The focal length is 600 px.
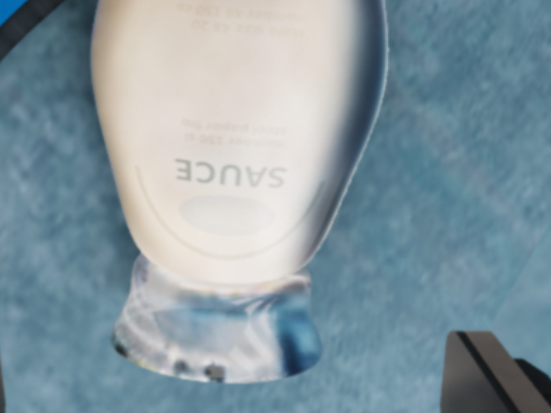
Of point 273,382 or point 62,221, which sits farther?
point 273,382

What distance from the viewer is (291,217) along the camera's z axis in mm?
189

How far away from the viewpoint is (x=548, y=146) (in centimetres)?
22.9

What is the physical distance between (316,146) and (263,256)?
4.0cm

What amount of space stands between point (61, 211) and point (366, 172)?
0.393ft

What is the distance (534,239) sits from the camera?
0.243 m

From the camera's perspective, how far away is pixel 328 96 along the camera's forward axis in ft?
0.571

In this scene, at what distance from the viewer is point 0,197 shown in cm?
22.8

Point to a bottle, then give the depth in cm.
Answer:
(259,155), 17.6 cm

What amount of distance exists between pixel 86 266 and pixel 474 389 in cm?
17.6

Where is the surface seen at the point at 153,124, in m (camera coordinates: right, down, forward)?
(-0.036, -0.024, 0.174)

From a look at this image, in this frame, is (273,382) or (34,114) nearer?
(34,114)

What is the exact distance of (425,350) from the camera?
26.1 cm

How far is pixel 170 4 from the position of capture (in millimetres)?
163

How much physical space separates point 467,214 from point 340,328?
7.0cm

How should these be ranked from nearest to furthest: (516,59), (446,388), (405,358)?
(446,388) < (516,59) < (405,358)

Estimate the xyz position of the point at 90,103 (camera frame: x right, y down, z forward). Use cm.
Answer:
(-6.8, -3.8, 21.5)

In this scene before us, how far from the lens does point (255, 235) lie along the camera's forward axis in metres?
0.188
